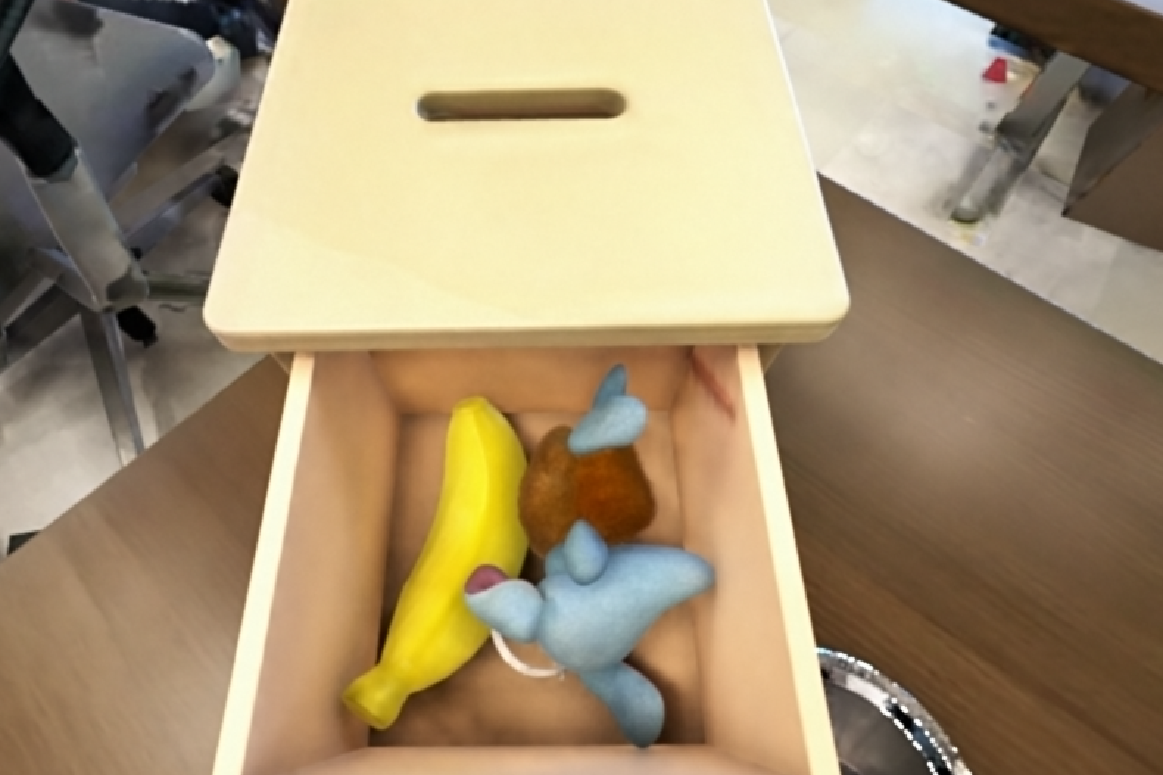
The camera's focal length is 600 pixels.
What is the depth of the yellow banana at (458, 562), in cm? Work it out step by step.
Actual span ≈ 8.3 cm
Edge pixels: (405, 699), (511, 427)
Span in the image = √((511 − 405)² + (699 − 427)²) = 292 px
Depth = focal length × actual span / span in the image = 600 × 8.3 / 292 = 17.1 cm
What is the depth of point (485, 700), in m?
0.187
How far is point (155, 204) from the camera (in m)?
1.221
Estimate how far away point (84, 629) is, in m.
0.211
